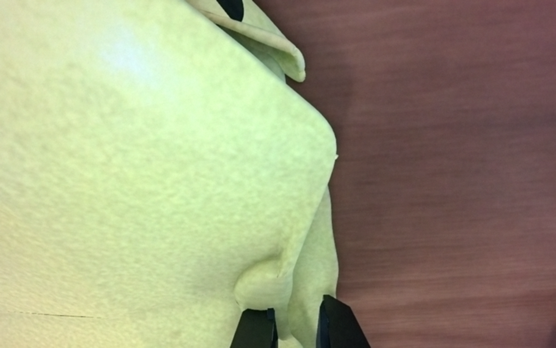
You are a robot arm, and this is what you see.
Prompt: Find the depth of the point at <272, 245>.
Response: The point at <272, 245> sits about 8.7 cm away.

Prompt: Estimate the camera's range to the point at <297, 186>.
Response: 7.1 cm, roughly.

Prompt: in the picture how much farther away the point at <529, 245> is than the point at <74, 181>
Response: Something like 4.2 cm.

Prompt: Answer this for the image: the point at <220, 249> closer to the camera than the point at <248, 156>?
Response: No.

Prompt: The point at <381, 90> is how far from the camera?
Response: Roughly 8.0 cm from the viewpoint.

